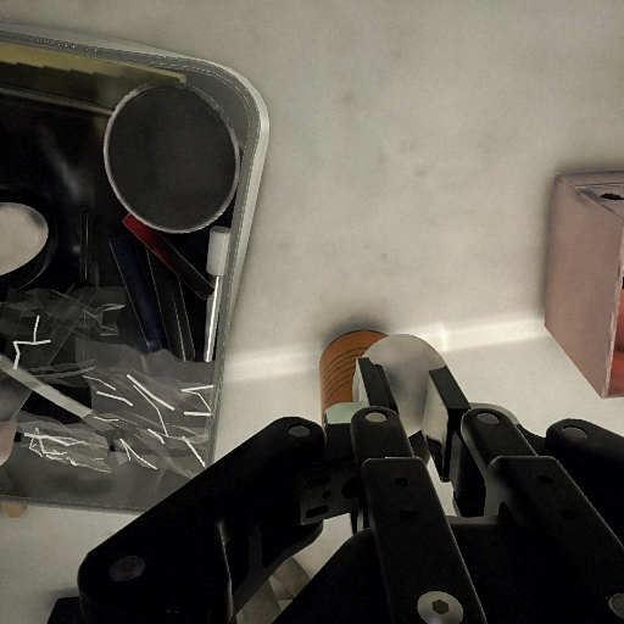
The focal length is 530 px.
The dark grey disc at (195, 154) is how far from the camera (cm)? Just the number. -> 21.1
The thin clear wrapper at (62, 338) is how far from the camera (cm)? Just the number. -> 23.9
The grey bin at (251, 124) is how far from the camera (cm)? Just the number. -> 18.9
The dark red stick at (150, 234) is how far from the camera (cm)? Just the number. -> 22.4
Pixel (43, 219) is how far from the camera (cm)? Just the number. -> 21.7
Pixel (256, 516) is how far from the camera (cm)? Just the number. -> 10.3
